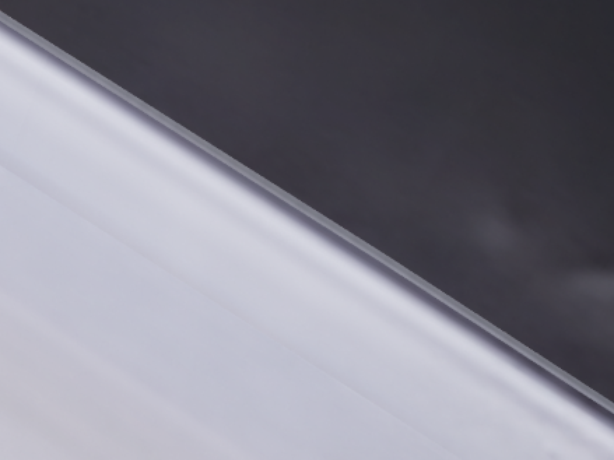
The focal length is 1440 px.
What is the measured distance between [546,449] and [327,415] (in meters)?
0.04

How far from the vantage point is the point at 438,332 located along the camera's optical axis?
0.823 ft

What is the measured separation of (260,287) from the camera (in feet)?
0.83

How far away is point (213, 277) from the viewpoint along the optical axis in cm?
25.4

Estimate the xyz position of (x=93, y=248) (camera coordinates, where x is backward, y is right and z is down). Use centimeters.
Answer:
(-26.5, -3.9, 0.3)

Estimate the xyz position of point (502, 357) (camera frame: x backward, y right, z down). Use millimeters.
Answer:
(-250, 34, 22)

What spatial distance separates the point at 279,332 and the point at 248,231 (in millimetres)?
19

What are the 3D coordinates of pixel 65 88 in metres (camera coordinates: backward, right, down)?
(-0.260, -0.043, -0.025)

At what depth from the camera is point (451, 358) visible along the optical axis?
0.821 ft

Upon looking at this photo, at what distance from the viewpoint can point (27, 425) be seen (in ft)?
1.09

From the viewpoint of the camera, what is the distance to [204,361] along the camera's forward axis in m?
0.27

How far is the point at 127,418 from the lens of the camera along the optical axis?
0.999ft

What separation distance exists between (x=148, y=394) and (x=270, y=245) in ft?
0.18

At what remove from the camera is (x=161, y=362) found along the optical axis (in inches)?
11.05

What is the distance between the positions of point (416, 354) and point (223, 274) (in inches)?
1.44

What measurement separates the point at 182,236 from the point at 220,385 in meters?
0.04

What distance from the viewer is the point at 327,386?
255mm
